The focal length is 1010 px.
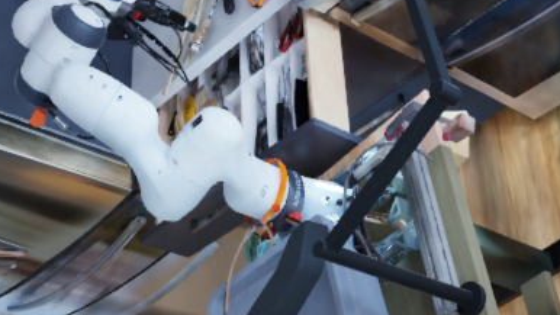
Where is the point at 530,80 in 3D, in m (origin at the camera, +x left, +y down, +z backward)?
(-0.646, -0.198, -2.600)

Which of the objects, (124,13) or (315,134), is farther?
(124,13)

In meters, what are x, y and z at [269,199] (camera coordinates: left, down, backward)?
(0.021, 0.081, -1.956)

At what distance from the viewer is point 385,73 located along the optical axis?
2.639 m

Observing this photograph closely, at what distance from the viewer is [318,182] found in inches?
79.46

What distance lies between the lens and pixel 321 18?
2365 mm

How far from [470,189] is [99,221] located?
3.470 ft

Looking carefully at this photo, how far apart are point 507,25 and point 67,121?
1127mm

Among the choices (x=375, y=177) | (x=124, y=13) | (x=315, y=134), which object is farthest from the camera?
(x=124, y=13)

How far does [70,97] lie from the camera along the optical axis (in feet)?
5.968

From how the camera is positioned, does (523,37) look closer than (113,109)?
No

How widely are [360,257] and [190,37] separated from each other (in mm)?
1141

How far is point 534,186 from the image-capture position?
2731 millimetres

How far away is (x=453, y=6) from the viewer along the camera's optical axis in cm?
232.7

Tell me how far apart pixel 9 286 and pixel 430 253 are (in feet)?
5.402

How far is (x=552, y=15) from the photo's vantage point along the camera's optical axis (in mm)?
2278

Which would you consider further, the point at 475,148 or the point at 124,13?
the point at 475,148

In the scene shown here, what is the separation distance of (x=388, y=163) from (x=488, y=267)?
1.029 metres

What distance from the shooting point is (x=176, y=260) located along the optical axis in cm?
295.6

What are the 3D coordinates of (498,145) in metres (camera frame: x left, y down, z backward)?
(-0.623, -0.033, -2.880)

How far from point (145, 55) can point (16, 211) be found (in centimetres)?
54.0

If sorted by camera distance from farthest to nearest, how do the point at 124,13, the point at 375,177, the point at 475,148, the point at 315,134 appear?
the point at 475,148, the point at 124,13, the point at 315,134, the point at 375,177

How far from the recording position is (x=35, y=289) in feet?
10.082
